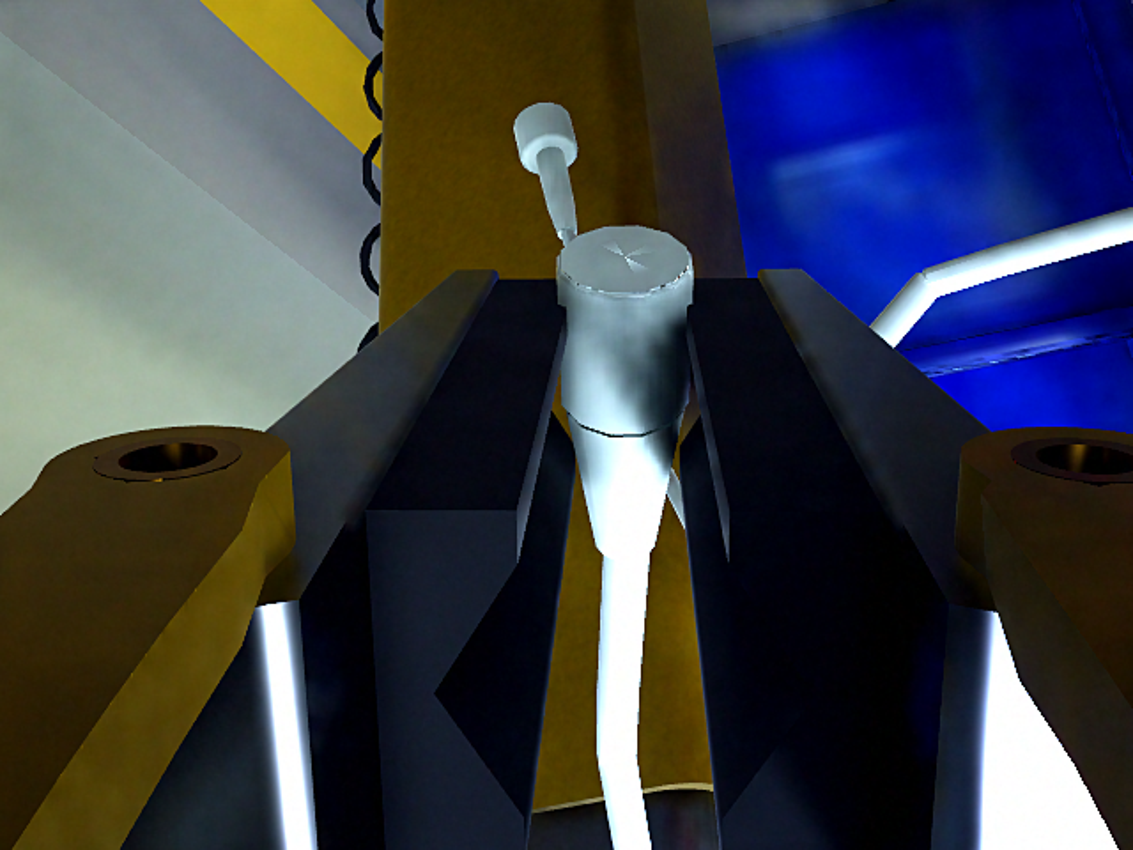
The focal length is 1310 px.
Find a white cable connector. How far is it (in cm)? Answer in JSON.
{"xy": [618, 397], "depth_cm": 11.7}
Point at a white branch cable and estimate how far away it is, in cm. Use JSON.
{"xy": [1024, 254], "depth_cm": 19.0}
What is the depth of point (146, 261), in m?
1.433
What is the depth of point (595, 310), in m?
0.112
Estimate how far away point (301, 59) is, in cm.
118.2
